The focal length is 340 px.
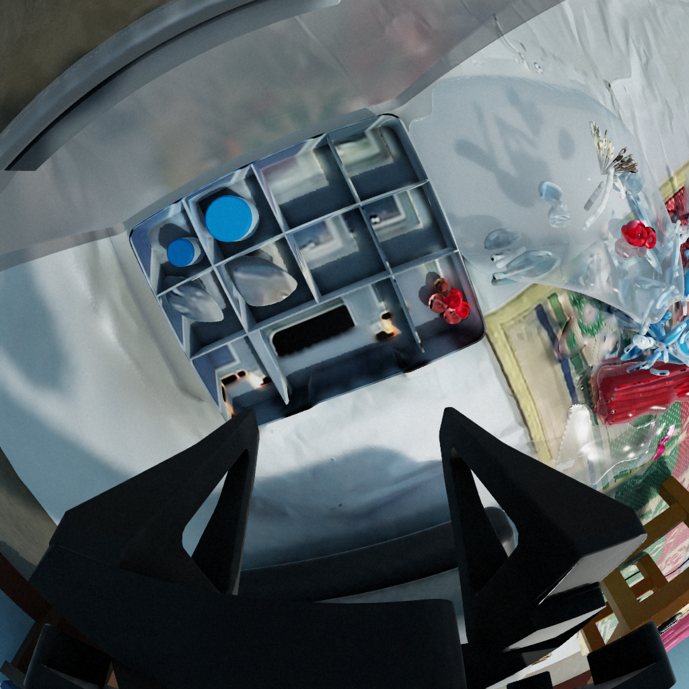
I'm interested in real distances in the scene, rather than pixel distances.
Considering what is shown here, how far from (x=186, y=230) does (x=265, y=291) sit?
11.2cm

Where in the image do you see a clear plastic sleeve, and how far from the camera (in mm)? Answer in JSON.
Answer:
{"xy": [604, 459], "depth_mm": 398}

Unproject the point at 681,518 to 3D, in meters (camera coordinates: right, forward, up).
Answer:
(0.628, 0.360, -0.324)

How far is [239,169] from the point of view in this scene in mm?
268

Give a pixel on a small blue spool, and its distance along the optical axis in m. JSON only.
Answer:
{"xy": [177, 251], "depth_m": 0.288}

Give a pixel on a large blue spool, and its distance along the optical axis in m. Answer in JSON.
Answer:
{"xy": [229, 225], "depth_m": 0.285}

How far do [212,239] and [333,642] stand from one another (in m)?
0.34

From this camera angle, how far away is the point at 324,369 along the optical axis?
35.9cm

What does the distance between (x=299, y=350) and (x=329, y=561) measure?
28.8 centimetres

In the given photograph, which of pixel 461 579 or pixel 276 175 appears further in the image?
pixel 276 175

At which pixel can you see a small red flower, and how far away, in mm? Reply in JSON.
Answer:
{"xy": [454, 301], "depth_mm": 324}

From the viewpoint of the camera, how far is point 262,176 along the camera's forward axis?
289mm

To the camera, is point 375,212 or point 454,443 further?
point 375,212

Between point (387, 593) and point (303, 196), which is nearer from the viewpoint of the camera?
point (303, 196)

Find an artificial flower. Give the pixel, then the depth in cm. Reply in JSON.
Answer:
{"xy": [622, 318], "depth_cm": 33.9}

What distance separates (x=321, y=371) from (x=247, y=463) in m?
0.25

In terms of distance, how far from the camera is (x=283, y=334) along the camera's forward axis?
34.8cm

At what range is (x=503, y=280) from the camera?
0.30 meters

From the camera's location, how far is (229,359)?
0.35 metres

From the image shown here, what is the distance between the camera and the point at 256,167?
0.913 ft

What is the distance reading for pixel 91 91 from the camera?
0.05 meters

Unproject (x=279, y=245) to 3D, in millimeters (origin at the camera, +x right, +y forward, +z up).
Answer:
(-63, 323, 96)
